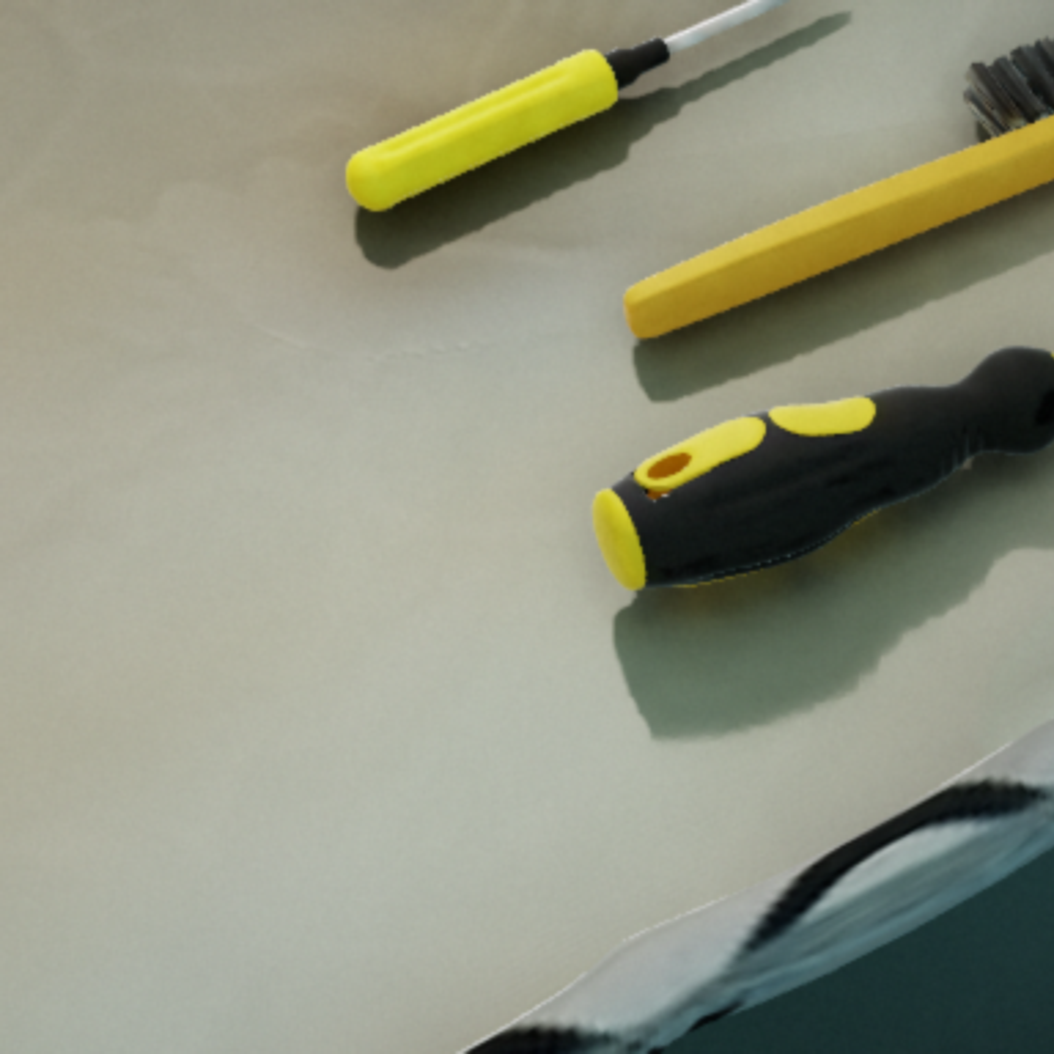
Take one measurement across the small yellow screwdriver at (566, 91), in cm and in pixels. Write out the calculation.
Physical size ≈ 1.5 cm
Endpoints: (554, 63), (580, 120)
Size in pixels = sqrt((580 - 554)^2 + (120 - 63)^2) = 63 px
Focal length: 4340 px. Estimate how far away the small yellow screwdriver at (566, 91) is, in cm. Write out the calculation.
Distance = focal length * physical size / size in pixels = 4340 * 1.5 / 63 = 103.3 cm
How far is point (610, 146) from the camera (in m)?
1.034
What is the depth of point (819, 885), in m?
0.904
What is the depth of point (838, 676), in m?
0.940
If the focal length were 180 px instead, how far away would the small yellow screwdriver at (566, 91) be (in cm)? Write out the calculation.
Distance = focal length * physical size / size in pixels = 180 * 1.5 / 63 = 4.3 cm
